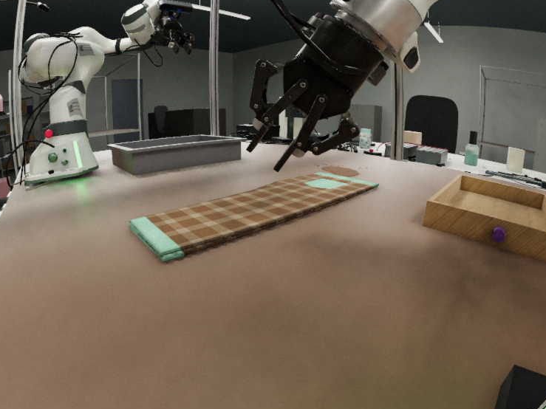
closer one (the box located at (502, 228), the tub located at (195, 151)): The box
distance from camera to the point at (131, 277): 0.251 m
the point at (390, 276) camera distance: 0.265 m
the point at (28, 392) depth estimate: 0.107 m
